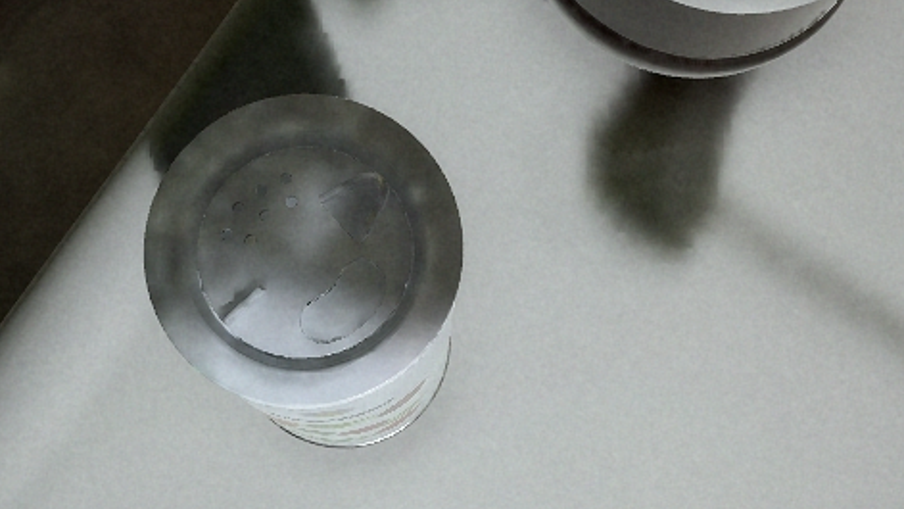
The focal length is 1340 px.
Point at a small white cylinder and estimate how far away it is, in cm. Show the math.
Location: (340, 292)
Opposite edges: (227, 391), (406, 129)
Apparent size = √((406 − 227)² + (391 − 129)²) = 317 px
Actual size ≈ 4.0 cm
Depth = focal length × actual size ÷ apparent size = 1340 × 4.0 ÷ 317 = 16.9 cm
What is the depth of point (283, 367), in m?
0.168
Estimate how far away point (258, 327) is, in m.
0.171
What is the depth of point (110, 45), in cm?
121.1
